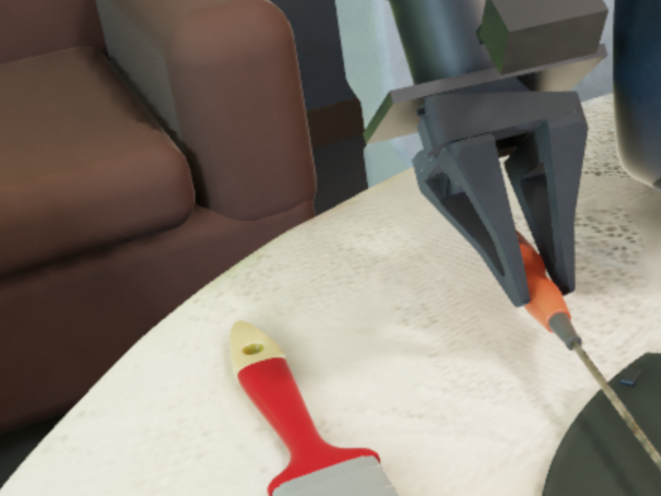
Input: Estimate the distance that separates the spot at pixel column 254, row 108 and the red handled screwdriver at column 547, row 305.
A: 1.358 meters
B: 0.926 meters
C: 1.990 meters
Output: A
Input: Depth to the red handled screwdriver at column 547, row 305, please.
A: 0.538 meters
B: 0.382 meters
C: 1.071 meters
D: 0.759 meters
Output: A
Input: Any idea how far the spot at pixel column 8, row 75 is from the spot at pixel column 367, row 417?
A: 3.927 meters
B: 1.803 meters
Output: B
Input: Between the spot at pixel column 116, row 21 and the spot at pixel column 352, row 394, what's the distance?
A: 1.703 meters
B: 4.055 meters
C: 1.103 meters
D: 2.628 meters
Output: A
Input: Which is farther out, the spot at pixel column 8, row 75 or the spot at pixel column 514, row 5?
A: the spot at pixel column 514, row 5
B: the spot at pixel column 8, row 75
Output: B
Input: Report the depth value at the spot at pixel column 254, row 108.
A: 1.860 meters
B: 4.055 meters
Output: A
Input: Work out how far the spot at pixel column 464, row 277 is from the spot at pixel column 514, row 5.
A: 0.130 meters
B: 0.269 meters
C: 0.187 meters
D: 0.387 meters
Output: C
